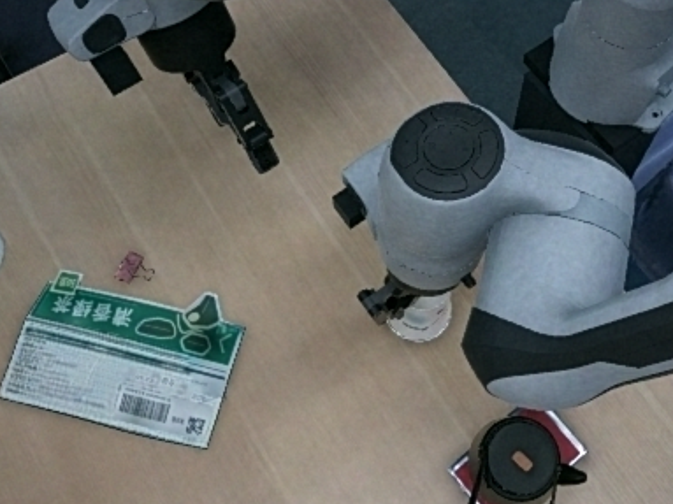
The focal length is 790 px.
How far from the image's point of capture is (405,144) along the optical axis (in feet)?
1.606

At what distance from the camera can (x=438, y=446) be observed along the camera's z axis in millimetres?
840

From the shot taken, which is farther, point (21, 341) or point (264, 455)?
point (21, 341)

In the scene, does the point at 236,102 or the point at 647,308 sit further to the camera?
the point at 236,102

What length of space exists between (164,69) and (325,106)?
368 millimetres

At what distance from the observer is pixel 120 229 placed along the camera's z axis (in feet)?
3.168

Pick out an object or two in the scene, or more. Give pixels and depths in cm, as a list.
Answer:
- black teapot (491,485): 75.2 cm

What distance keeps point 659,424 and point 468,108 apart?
504 mm

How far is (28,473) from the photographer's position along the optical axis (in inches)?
34.54

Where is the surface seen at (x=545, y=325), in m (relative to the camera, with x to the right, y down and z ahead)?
(0.125, 0.044, 0.465)

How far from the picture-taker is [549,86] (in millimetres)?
973

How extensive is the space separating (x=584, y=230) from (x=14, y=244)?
711 millimetres

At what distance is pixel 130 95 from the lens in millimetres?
1030

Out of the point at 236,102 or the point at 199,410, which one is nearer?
the point at 236,102

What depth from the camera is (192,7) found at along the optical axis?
23.87 inches

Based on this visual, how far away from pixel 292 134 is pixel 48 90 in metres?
0.317

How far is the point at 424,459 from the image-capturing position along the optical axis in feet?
2.746

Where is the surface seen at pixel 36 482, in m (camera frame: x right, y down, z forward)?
(-0.303, 0.233, 0.873)
